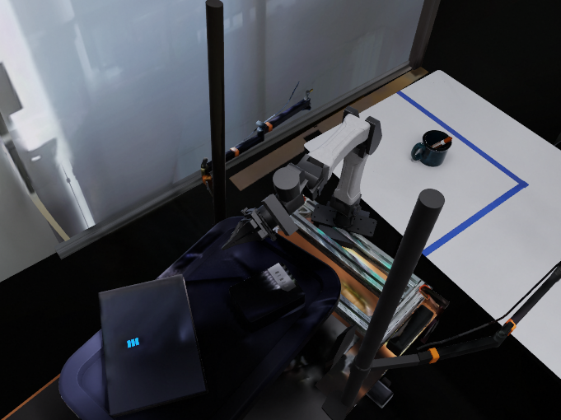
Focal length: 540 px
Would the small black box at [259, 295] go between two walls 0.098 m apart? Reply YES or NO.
NO
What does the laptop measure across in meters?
about 0.21 m
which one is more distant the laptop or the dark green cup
the dark green cup
